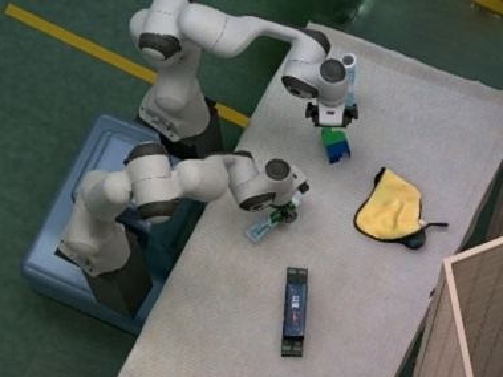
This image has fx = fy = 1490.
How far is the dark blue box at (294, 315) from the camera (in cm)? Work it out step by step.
Real size ≈ 16.6 cm
Edges: (293, 338), (297, 284)
Size in the image = √((297 − 293)² + (338 − 284)²) = 54 px
Distance from the camera = focal length × real size / size in the image = 1490 × 16.6 / 54 = 458.0 cm
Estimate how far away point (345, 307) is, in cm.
442.9
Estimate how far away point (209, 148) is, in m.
4.81
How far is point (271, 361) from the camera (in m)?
4.42
